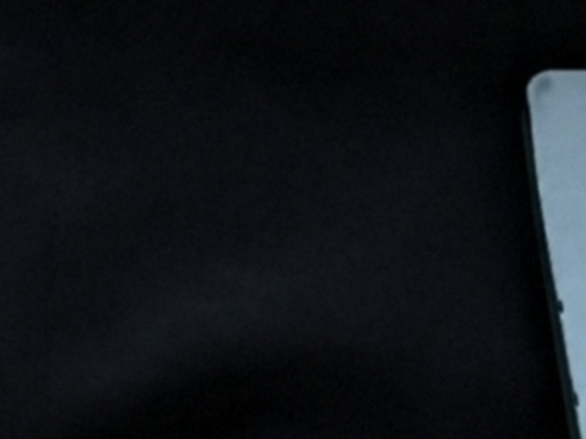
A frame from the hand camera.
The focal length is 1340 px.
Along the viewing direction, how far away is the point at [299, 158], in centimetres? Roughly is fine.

About 25 centimetres.

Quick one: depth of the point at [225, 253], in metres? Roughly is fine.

About 0.24 metres.

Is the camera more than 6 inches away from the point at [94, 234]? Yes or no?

Yes.

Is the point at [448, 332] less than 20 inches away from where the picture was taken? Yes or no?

Yes.

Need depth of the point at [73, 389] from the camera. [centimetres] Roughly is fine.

About 21 centimetres.

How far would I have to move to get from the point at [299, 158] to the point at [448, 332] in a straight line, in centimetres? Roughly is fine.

About 4 centimetres.

